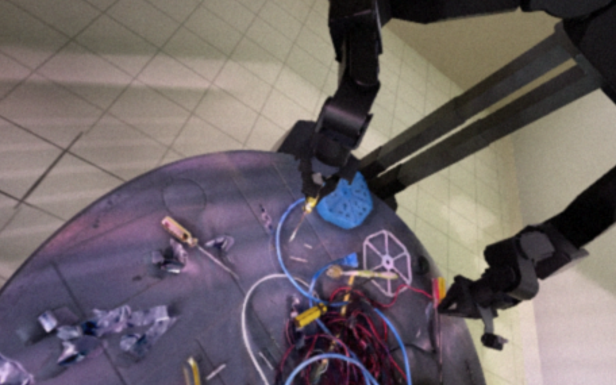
Prompt: What is the depth value of the crumpled shiny scraps at [96, 328] (inches)?
Response: 19.2

Prompt: From the camera's point of view, is pixel [372, 360] more than 60 in away? Write 1 for yes and 0 for no.
Response: 0

Prompt: Compared with pixel [368, 174], is pixel [358, 129] closer to the camera? Write 1 for yes and 0 for no.
Response: 1

Prompt: Checking: how far is pixel [392, 339] from my camera right now (inches)?
Response: 29.9

Prompt: How much distance separates the camera from pixel [243, 216] (inches)?
Response: 26.5

Prompt: Quick one: depth of pixel [18, 276] (inches)?
Response: 18.2

